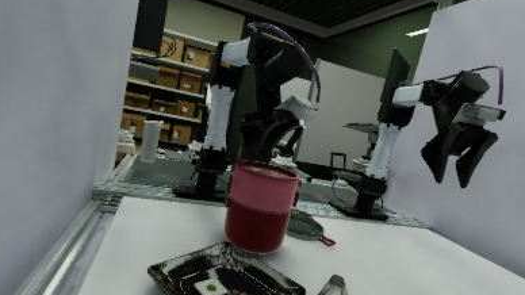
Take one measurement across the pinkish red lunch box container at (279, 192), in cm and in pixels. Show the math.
Actual size ≈ 16.0 cm
Edge pixels: (228, 183), (298, 198)
Size in the image = sqrt((298 - 228)^2 + (198 - 183)^2) = 72 px
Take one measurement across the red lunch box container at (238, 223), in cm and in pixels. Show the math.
Actual size ≈ 13.5 cm
Edge pixels: (224, 222), (285, 233)
Size in the image = sqrt((285 - 224)^2 + (233 - 222)^2) = 62 px
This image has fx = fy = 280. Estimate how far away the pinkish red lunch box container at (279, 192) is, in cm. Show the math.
Depth = focal length * actual size / size in the image = 280 * 16.0 / 72 = 62.2 cm
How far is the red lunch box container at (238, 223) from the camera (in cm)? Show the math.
Depth = focal length * actual size / size in the image = 280 * 13.5 / 62 = 61.0 cm
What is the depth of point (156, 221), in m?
0.657
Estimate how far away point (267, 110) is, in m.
0.576
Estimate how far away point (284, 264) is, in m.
0.584
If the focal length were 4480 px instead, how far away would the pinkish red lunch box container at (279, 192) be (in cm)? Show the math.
Depth = focal length * actual size / size in the image = 4480 * 16.0 / 72 = 995.6 cm
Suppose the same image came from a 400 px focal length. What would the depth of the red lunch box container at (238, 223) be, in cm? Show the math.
Depth = focal length * actual size / size in the image = 400 * 13.5 / 62 = 87.1 cm
